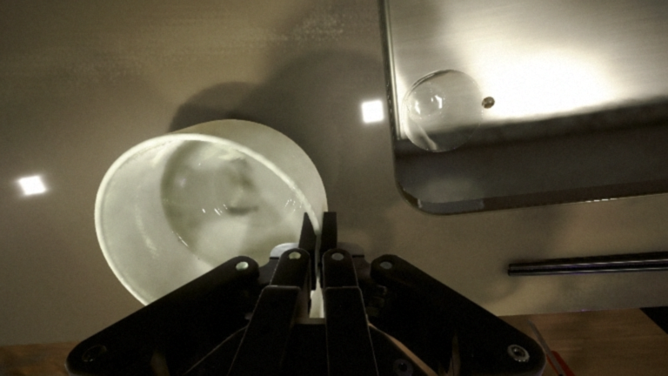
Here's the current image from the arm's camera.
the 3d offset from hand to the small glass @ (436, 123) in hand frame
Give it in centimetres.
Roughly 12.1 centimetres right, 1.1 centimetres up and 20.9 centimetres forward.
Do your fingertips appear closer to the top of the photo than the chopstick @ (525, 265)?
Yes.
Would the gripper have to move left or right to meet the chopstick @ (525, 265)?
Right, I think.
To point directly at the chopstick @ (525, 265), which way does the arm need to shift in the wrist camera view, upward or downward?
Needs to go down.
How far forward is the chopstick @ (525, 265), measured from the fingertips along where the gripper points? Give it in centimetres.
Something like 3.8 centimetres.
